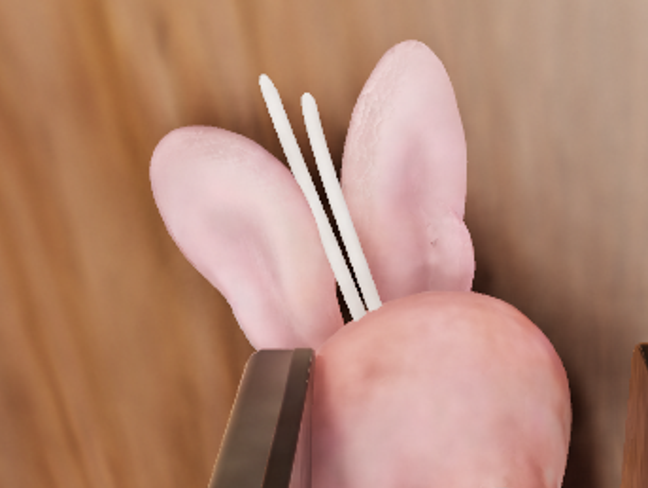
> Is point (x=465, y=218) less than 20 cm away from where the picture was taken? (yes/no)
yes
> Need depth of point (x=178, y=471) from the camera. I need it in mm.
121 mm
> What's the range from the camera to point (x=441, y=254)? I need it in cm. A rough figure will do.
10 cm
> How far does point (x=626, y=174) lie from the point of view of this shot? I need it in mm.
104 mm
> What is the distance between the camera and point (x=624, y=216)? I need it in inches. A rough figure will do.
4 in
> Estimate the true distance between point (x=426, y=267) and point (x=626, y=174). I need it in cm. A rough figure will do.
2 cm
